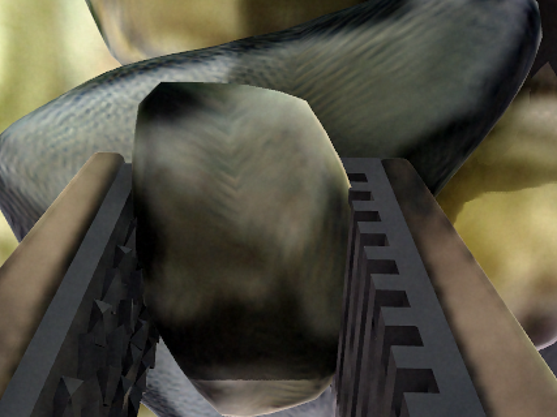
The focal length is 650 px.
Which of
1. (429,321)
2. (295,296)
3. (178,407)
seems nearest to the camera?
(429,321)

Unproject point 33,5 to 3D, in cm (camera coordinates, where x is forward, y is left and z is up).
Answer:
(8.8, 3.4, 2.8)

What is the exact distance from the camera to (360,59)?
7.2 centimetres

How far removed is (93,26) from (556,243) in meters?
0.078

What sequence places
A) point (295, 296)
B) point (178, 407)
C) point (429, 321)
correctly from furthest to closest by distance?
point (178, 407) > point (295, 296) > point (429, 321)

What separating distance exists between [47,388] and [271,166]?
2.7 centimetres

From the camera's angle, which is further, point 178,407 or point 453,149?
point 178,407

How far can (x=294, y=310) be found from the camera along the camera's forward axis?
0.062 meters

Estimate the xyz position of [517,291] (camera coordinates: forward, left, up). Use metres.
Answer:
(0.105, -0.038, -0.013)

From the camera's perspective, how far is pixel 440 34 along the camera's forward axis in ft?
0.231

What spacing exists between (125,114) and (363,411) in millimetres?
47

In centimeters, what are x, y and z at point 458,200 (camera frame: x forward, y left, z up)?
(10.5, -2.9, 0.1)

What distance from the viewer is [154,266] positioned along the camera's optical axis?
6.1cm

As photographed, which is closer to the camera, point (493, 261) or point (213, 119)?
point (213, 119)

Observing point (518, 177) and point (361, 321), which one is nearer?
point (361, 321)

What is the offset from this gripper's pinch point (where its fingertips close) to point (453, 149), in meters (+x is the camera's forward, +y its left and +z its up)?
(0.004, -0.023, 0.012)

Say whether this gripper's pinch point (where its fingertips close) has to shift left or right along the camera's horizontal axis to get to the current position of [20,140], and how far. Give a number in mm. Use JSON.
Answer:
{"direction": "left", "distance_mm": 30}

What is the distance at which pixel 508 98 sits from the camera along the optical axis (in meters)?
0.073

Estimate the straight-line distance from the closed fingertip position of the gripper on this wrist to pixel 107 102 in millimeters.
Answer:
27

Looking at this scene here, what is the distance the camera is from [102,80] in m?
0.078

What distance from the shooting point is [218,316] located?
62mm

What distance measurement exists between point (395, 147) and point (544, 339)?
0.051m

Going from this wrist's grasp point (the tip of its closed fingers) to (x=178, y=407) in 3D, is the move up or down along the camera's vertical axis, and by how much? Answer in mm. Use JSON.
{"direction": "down", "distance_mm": 25}

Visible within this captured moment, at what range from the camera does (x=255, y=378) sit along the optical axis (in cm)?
6.6

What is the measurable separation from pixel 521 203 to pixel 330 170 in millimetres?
58

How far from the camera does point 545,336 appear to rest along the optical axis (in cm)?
10.5
